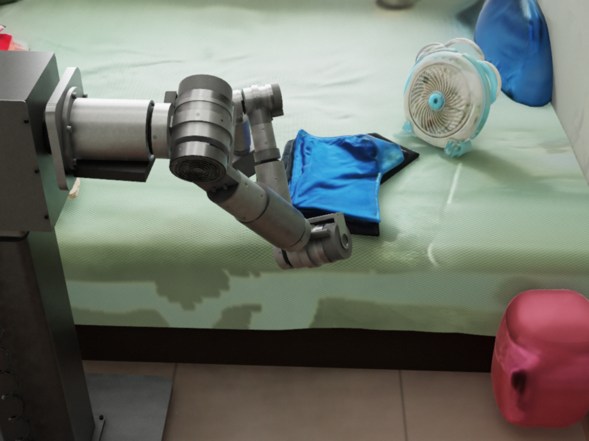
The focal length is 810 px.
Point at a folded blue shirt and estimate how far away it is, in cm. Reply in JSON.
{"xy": [333, 169], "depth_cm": 197.9}
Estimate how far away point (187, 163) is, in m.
1.30
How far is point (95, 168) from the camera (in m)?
1.35
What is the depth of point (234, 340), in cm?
210.0
